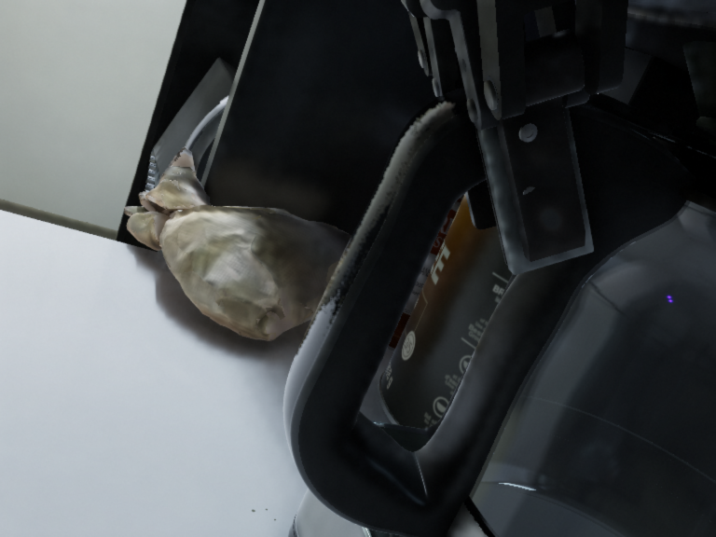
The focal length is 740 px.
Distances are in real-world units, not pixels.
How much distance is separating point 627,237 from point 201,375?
269 millimetres

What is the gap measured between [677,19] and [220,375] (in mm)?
302

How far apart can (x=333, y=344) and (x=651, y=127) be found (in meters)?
0.097

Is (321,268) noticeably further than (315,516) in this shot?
Yes

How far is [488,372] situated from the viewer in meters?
0.210

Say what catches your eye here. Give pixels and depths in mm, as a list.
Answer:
- crumpled brown bag (240,276): 444 mm

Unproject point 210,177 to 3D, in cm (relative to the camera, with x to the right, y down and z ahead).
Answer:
(-10.9, -6.7, 54.1)

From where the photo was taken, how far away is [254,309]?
0.441 meters

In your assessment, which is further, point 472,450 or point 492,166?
point 472,450

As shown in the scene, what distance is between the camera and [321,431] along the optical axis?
7.94 inches

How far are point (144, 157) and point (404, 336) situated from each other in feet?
3.452

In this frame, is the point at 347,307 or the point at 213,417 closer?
the point at 347,307

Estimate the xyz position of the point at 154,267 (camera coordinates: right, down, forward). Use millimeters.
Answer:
(-141, -1, 508)

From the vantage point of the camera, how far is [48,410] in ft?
1.058

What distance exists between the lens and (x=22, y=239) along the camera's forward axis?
0.469 metres

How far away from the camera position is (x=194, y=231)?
18.32 inches

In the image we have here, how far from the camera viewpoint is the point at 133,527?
278 millimetres

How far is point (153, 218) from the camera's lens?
502 mm
